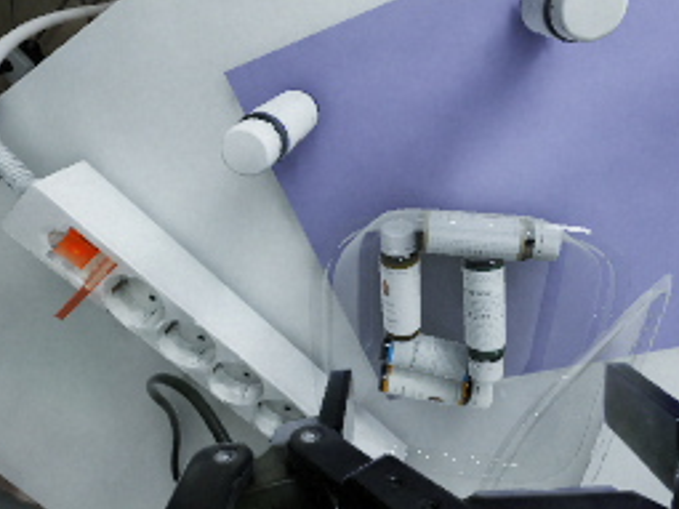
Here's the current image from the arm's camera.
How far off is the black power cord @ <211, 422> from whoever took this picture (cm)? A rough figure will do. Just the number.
26
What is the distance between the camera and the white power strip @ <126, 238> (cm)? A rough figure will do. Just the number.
29
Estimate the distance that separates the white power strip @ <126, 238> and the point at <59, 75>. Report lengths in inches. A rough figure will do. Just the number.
4
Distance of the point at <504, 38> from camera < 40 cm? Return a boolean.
true
